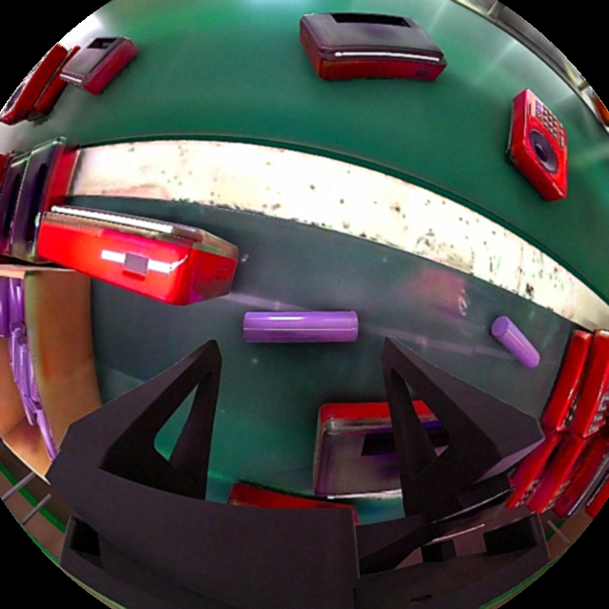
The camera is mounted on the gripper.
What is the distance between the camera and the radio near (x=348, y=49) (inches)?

Approximately 4.3 in.

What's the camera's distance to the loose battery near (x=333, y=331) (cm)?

13.8 cm or so.

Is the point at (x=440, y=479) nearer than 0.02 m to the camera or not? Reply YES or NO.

NO.

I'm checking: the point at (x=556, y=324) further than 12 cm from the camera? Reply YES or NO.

YES.

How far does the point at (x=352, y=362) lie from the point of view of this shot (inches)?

Approximately 6.2 in.

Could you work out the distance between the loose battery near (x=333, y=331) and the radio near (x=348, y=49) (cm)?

Around 20.1 cm, point to point.

